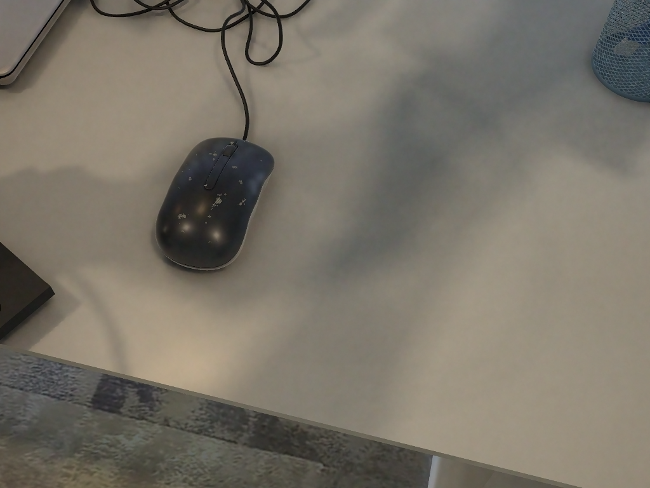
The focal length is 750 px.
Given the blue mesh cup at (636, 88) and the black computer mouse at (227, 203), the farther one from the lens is the blue mesh cup.
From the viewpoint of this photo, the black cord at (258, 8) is 66.0 cm away.
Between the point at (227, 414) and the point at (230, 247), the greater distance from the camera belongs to the point at (227, 414).
